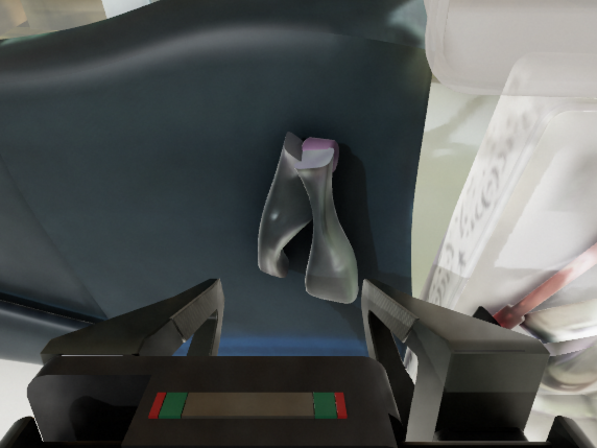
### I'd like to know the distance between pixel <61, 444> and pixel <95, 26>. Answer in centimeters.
Pixel <61, 444> and pixel <95, 26> are 16 cm apart.

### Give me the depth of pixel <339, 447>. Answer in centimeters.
Pixel <339, 447> lies at roughly 6 cm from the camera.

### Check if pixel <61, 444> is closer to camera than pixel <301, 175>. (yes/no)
Yes.

